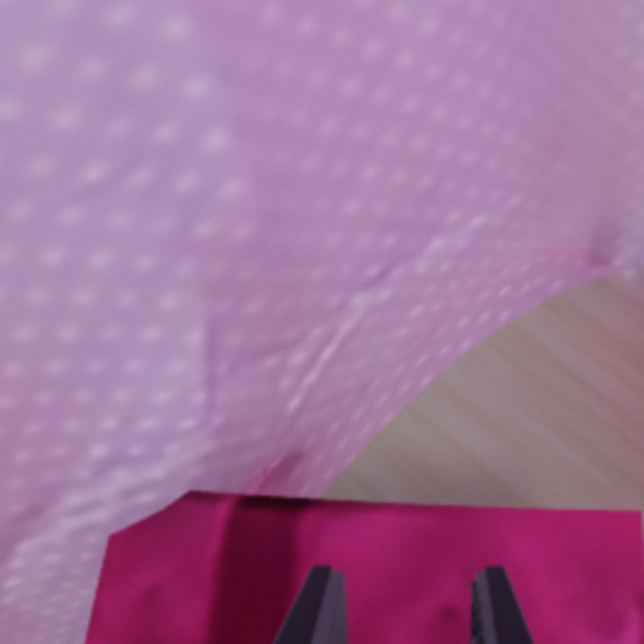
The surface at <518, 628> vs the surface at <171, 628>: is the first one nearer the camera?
Yep.

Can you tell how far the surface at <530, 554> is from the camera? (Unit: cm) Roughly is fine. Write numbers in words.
Nineteen centimetres.

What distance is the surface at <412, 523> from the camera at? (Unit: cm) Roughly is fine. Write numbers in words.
Twenty-one centimetres.

